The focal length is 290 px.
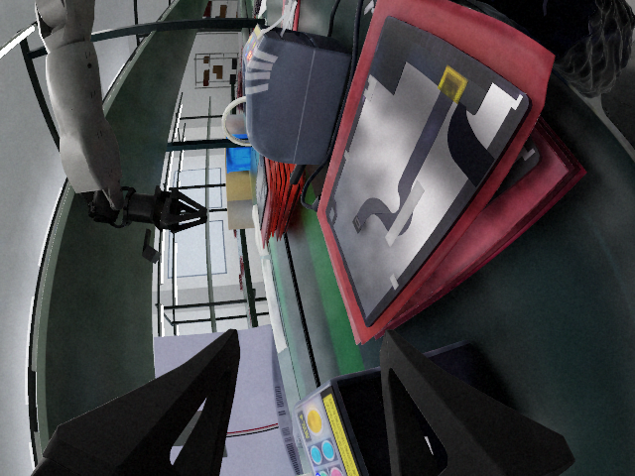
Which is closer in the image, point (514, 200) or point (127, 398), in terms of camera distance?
point (127, 398)

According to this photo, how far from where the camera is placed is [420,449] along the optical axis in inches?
2.93

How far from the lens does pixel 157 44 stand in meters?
0.963

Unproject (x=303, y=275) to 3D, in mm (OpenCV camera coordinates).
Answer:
(-35, 90, 706)

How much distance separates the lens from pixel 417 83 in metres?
0.168

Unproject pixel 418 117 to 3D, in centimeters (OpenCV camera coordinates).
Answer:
(6.5, -7.8, 17.3)

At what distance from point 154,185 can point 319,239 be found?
0.929 meters

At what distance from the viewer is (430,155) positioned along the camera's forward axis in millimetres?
167

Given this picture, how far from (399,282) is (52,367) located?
0.500 m

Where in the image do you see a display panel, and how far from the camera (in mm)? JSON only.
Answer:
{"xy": [449, 102], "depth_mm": 143}

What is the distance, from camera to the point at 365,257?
263mm

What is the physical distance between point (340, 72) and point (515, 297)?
340 mm

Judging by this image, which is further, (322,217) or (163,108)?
(163,108)

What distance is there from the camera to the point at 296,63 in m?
0.331

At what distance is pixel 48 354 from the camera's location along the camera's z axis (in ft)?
0.941

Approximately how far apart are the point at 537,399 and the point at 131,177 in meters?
1.047

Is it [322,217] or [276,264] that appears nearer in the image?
[322,217]

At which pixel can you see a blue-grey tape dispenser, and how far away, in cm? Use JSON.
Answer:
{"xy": [300, 100], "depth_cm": 37.5}

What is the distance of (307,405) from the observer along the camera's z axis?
0.163 meters
